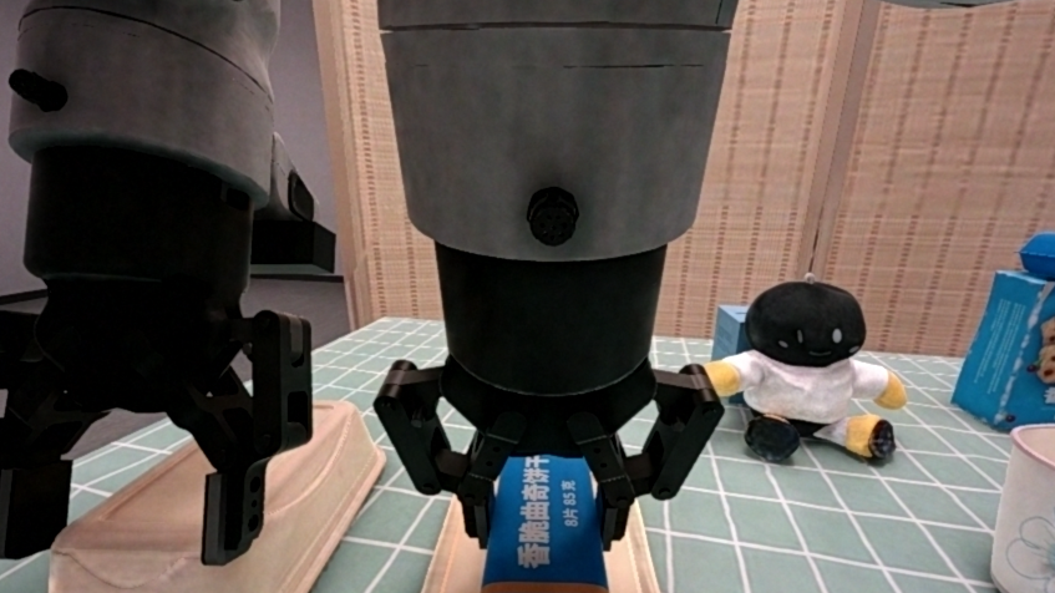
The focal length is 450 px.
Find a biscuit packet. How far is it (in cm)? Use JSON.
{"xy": [549, 525], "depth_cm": 20.8}
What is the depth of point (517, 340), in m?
0.13
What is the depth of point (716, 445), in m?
0.38
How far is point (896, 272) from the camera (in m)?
0.91
